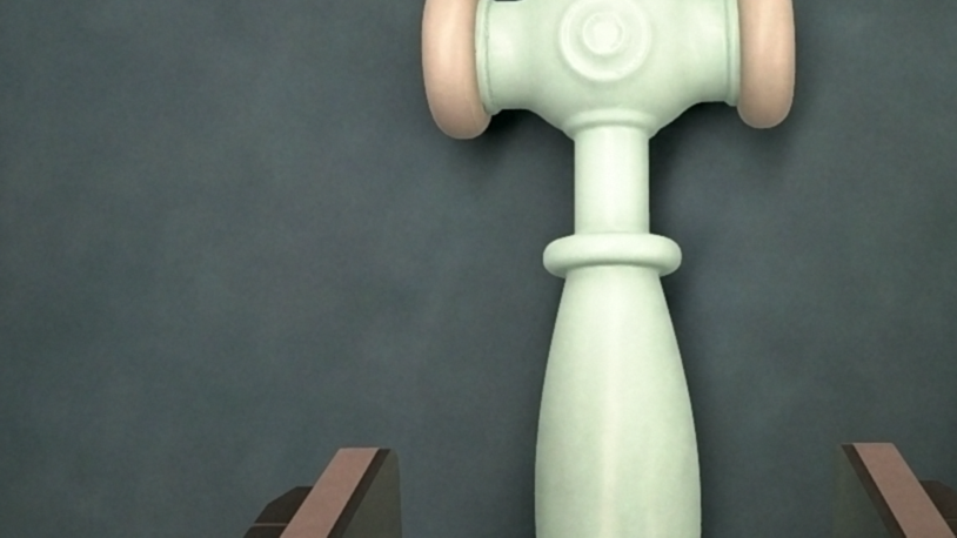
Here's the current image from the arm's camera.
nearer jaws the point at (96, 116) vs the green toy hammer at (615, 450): the green toy hammer at (615, 450)
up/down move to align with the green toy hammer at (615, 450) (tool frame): down 1.0cm
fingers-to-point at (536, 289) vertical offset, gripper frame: up 0.8cm
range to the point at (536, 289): 23.9cm
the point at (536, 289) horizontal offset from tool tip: left 1.7cm
